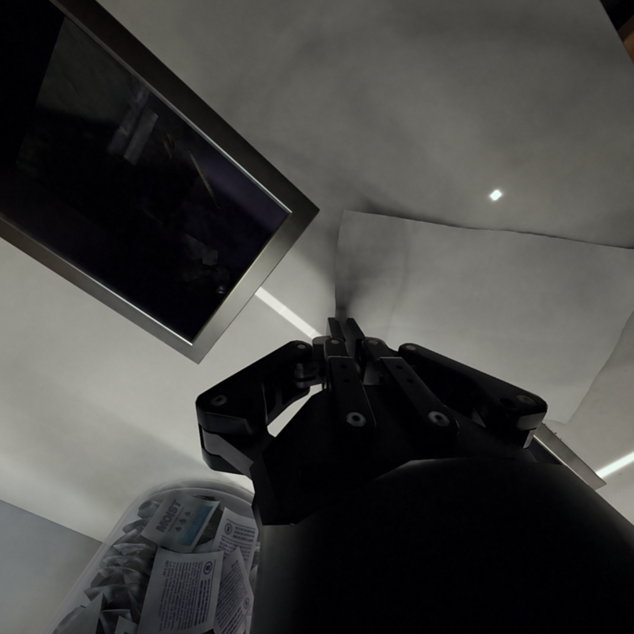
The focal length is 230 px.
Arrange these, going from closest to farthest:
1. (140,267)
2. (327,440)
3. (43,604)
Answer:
(327,440) → (140,267) → (43,604)

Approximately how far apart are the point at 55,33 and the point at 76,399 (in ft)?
1.128

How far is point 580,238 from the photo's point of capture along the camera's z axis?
18.8 cm

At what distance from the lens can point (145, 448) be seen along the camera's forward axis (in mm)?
275

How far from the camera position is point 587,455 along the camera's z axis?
274 millimetres

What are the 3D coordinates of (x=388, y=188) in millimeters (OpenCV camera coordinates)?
(54, -99, 176)

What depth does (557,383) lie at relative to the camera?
0.234 m

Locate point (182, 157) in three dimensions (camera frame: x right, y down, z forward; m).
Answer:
(-0.286, -0.337, 0.482)

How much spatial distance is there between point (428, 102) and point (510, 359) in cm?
22.6

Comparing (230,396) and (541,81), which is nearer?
(230,396)

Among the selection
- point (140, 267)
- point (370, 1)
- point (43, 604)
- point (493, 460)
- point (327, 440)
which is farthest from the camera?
point (43, 604)

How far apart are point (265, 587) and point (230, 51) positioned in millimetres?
250

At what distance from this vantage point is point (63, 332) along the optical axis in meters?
0.222

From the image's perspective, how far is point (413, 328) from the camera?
0.216m

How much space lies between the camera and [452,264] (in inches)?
7.68

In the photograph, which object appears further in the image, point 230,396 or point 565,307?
point 565,307

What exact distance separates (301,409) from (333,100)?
19.8 centimetres

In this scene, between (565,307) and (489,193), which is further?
(565,307)

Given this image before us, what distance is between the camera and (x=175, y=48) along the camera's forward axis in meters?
0.148

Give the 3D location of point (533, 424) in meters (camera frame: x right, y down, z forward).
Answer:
(0.078, 0.039, 0.084)

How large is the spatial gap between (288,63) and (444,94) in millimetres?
107

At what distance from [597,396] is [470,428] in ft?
0.977

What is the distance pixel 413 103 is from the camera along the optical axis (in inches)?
6.21
